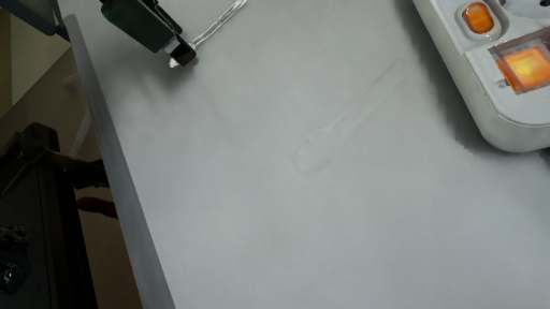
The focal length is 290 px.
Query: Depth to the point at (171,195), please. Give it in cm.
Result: About 27.4 cm
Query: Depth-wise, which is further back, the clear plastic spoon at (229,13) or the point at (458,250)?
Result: The clear plastic spoon at (229,13)
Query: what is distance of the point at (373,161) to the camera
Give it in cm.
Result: About 20.2 cm
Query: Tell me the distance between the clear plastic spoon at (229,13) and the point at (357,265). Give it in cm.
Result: About 29.9 cm
